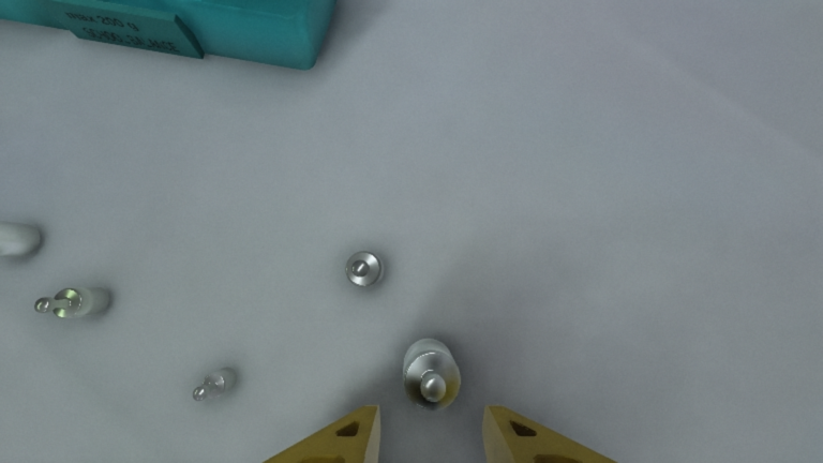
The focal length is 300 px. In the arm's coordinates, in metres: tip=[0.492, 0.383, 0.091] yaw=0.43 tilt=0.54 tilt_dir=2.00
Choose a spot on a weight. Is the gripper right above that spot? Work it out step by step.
Weight: pixel (64, 299)
Where the gripper would land: (430, 408)
Offset right in the image ~ -0.134 m
Offset up in the image ~ 0.034 m
Image right, in the arm's axes = (cos(yaw), sin(yaw)) = (cos(0.43), sin(0.43)) = (0.909, 0.417)
Image up, in the arm's axes = (-sin(yaw), cos(yaw)) = (-0.417, 0.909)
Move = offset right * image right + offset up * image up = -0.134 * (0.909, 0.417) + 0.034 * (-0.417, 0.909) = (-0.136, -0.025) m
Target = tip + move = (0.492, 0.383) + (-0.136, -0.025) = (0.356, 0.358) m
Length of the move = sqrt((-0.136)**2 + (-0.025)**2) = 0.138 m
Lined up (within 0.02 m)? 0.138 >= 0.02, so no
